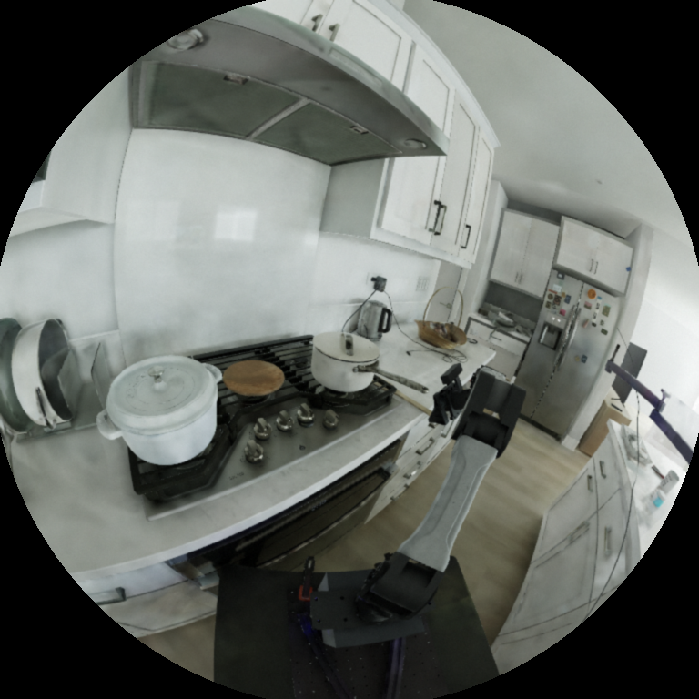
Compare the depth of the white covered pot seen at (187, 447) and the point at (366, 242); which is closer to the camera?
white covered pot seen at (187, 447)
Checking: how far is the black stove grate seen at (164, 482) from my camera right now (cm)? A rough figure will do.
31
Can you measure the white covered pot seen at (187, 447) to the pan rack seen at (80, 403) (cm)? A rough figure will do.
49
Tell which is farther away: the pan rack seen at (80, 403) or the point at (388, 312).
point at (388, 312)
